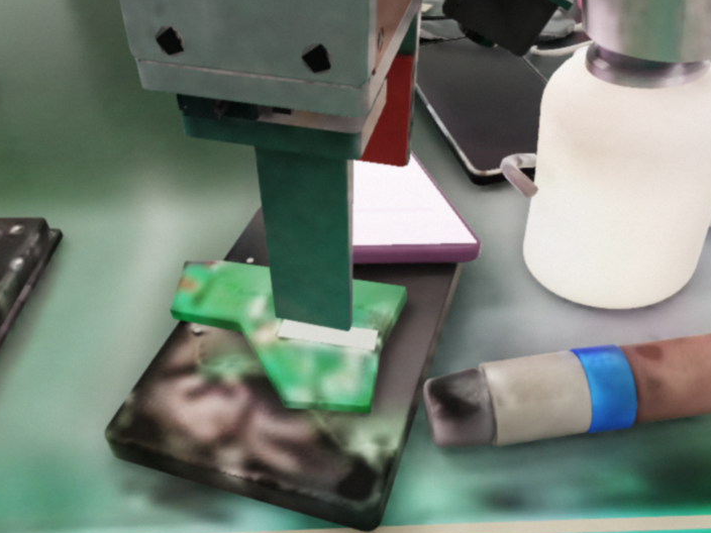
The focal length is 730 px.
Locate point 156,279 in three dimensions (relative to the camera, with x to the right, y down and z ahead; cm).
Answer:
(-9.6, 0.6, 34.7)

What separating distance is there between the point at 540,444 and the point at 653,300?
0.290 ft

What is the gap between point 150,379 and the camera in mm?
281

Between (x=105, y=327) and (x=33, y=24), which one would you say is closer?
(x=105, y=327)

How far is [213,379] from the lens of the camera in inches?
10.97

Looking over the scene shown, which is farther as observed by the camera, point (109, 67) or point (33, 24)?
point (33, 24)

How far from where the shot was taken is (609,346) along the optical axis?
266 millimetres

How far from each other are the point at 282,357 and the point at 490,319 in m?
0.095

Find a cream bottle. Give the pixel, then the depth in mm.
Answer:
[665, 169], 264 mm

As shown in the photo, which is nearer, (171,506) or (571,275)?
(171,506)

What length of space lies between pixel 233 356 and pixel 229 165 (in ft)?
0.542

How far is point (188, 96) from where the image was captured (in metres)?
0.134

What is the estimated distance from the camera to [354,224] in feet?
1.065

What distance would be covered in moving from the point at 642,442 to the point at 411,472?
0.276ft

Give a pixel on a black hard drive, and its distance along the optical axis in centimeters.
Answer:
(321, 462), 24.7 centimeters

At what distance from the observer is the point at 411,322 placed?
0.960 ft

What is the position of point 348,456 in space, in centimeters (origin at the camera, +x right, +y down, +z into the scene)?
(-0.2, 6.5, 24.8)

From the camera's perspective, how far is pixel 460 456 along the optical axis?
0.263 m

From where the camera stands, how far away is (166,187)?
406 mm
